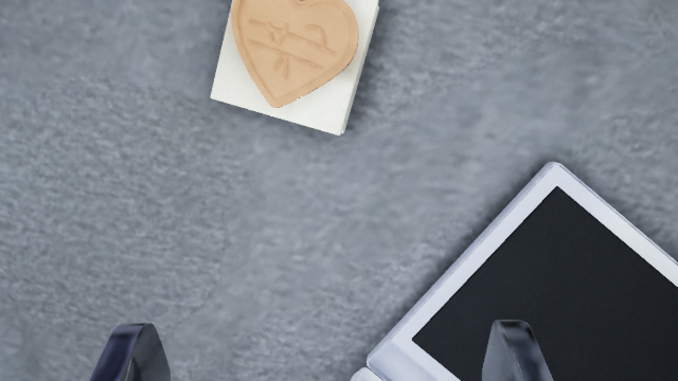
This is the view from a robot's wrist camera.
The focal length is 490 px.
Along the tool axis, point (x=53, y=107) sits beyond the tool tip by 118 mm.
Relative to my fingers, point (x=361, y=125) is on my right.
Point (x=53, y=107) is positioned to the gripper's left.
Horizontally, point (x=132, y=89) is offset from the gripper to the left.
